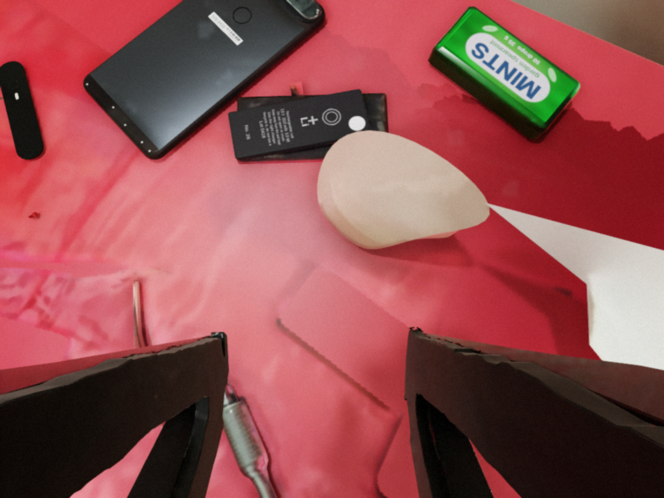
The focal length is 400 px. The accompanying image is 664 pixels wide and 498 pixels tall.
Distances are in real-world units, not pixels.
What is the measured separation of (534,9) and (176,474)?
0.366 meters

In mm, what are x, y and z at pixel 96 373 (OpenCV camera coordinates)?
(-22, 12, 37)

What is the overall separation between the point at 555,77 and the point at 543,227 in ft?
0.436

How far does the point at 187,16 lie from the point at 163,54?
0.032 meters

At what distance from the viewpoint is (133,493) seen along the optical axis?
60 millimetres

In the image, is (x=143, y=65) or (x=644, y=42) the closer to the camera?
(x=143, y=65)

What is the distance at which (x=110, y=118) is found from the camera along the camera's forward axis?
25.9cm

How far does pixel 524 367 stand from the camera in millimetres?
35

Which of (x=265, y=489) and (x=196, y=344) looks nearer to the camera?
(x=196, y=344)

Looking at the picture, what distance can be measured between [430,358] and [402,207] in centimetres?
15.4

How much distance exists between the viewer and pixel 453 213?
0.193 m

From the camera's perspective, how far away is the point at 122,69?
26.2 centimetres

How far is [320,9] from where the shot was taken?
26.9cm

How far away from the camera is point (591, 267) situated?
0.575 feet

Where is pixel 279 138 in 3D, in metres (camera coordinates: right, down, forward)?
(-0.034, -0.071, 0.255)

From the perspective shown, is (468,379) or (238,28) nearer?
(468,379)

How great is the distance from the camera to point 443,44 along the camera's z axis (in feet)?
0.842
